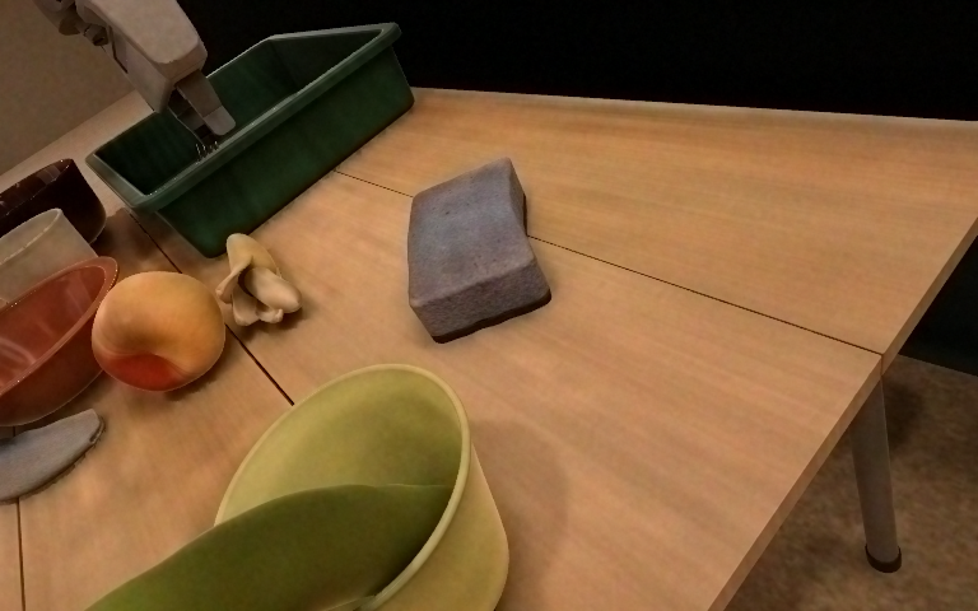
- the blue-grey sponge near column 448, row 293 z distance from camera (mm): 268
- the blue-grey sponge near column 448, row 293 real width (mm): 64
